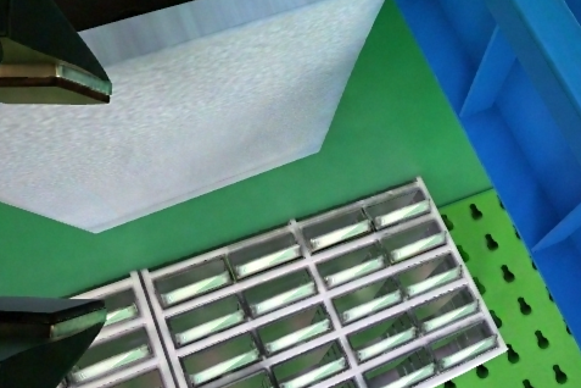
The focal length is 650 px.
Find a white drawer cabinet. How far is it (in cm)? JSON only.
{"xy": [267, 322], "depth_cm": 66.9}
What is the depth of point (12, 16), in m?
0.119
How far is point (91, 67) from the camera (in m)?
0.146
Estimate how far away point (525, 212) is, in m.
0.312
